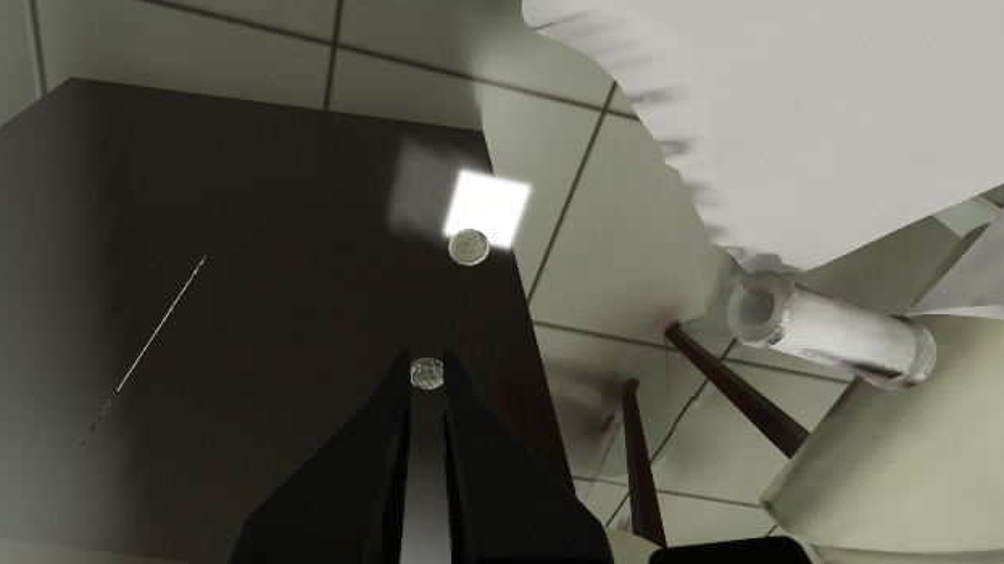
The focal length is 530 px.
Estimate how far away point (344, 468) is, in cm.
9.1
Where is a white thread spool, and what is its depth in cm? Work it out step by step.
Pixel: (814, 326)
Edges: (821, 363), (842, 300)
Apparent span = √((842 − 821)² + (363 − 300)²) = 66 px
Physical span ≈ 1.8 cm
Depth = focal length × physical span / apparent span = 530 × 1.8 / 66 = 14.5 cm
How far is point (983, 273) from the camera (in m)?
0.145
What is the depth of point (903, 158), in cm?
12.6
